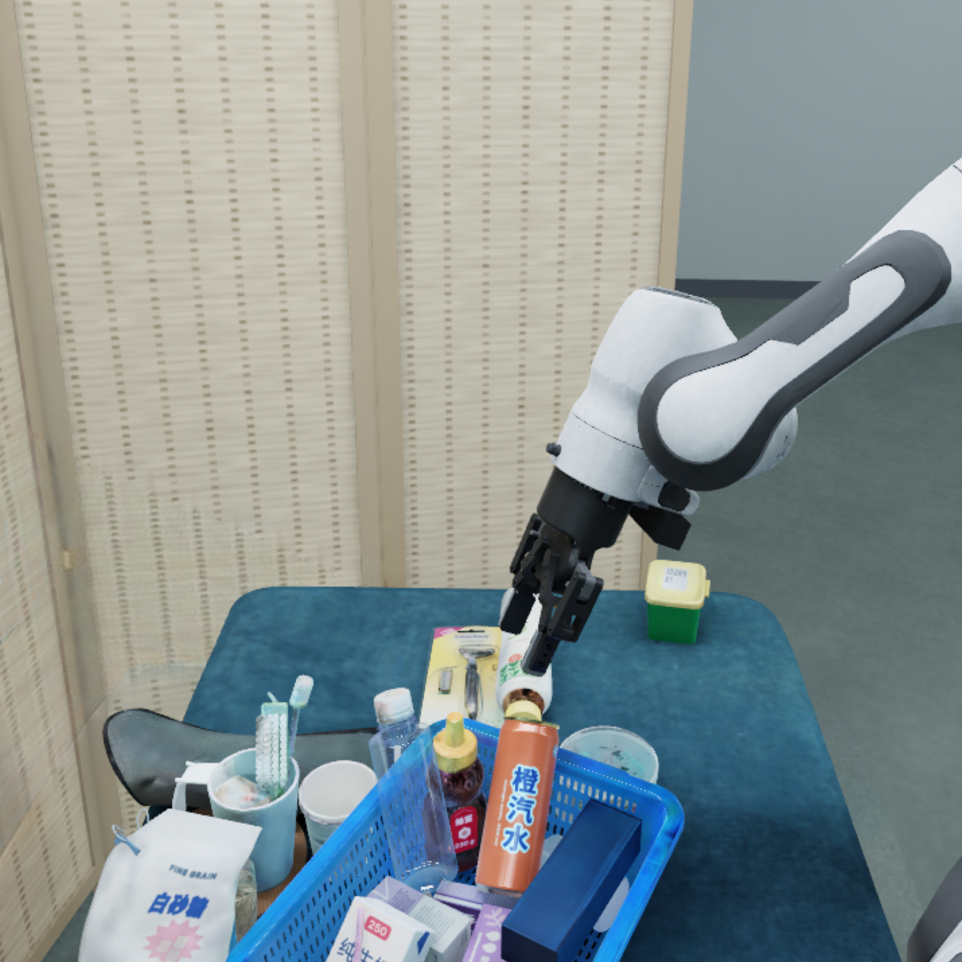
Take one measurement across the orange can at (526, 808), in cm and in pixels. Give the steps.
True span ~ 5.5 cm
Edge pixels: (488, 802), (548, 812)
Span in the image = sqrt((548 - 488)**2 + (812 - 802)**2) = 61 px
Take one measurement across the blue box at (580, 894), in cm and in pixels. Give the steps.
True span ~ 6.6 cm
Edge pixels: (539, 869), (604, 909)
Span in the image = sqrt((604 - 539)**2 + (909 - 869)**2) = 76 px
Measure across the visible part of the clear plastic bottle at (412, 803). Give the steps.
True span ~ 14.9 cm
Edge pixels: (396, 722), (430, 891)
Span in the image = sqrt((430 - 396)**2 + (891 - 722)**2) = 172 px
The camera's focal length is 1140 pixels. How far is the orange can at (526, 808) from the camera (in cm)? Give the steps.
Distance = focal length * true span / span in the image = 1140 * 5.5 / 61 = 102.8 cm
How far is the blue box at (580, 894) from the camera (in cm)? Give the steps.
Distance = focal length * true span / span in the image = 1140 * 6.6 / 76 = 99.0 cm
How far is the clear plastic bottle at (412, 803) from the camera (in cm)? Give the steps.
Distance = focal length * true span / span in the image = 1140 * 14.9 / 172 = 98.8 cm
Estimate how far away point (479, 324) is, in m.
1.805
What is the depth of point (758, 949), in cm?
100.8
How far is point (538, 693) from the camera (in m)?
1.250
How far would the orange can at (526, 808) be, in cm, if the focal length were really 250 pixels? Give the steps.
Distance = focal length * true span / span in the image = 250 * 5.5 / 61 = 22.5 cm
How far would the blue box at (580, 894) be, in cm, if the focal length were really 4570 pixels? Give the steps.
Distance = focal length * true span / span in the image = 4570 * 6.6 / 76 = 396.9 cm
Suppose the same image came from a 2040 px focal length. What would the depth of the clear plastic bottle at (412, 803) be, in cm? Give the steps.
Distance = focal length * true span / span in the image = 2040 * 14.9 / 172 = 176.7 cm
